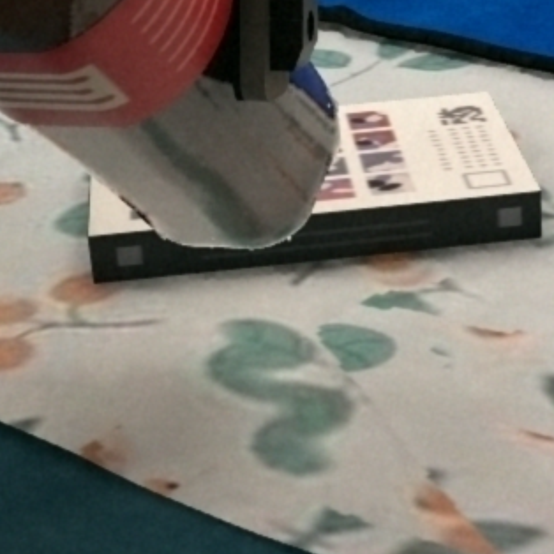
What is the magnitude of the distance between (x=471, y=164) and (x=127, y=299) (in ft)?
0.400

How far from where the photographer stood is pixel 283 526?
0.450 metres

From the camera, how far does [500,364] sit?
1.678 feet

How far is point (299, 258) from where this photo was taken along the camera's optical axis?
579 mm

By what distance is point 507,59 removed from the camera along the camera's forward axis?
72.7cm

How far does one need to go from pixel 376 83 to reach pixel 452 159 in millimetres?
127

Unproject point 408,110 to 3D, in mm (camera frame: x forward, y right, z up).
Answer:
(648, 47, 59)

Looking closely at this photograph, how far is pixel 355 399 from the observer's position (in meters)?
0.502

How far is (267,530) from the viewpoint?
44.9 centimetres

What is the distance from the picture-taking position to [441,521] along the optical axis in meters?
0.444

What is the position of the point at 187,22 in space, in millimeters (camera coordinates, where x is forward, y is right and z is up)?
(343, -17, 48)

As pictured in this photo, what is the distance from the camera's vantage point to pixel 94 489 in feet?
1.560

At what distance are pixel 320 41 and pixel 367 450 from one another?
1.095 feet

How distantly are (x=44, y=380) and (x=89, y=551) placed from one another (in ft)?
0.276

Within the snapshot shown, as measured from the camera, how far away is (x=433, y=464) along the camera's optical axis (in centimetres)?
46.9

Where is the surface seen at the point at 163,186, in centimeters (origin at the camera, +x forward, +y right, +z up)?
(40.7, -2.5, 2.0)

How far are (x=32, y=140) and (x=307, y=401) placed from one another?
235 mm

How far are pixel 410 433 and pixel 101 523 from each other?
0.277 feet
